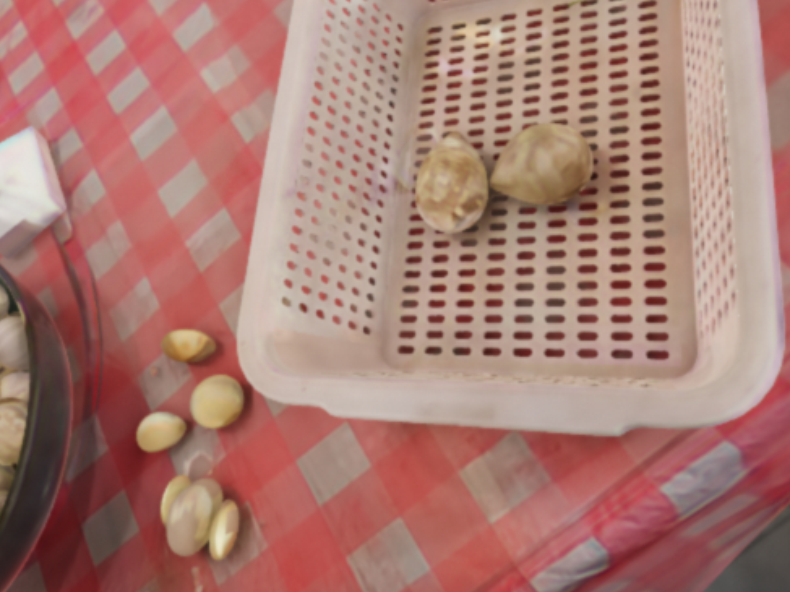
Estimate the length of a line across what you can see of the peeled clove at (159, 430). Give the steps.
True size: about 3.1 cm
Endpoints: (137, 441), (181, 420)
Size in pixels = sqrt((181 - 137)^2 + (441 - 420)^2) = 49 px
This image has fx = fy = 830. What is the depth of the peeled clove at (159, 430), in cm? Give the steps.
Depth = focal length * true size / size in pixels = 830 * 3.1 / 49 = 52.5 cm
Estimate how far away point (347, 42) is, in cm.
48.8
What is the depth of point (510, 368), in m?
0.420
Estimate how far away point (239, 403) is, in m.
0.484
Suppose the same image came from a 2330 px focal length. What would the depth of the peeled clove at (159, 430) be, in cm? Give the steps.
Depth = focal length * true size / size in pixels = 2330 * 3.1 / 49 = 147.4 cm
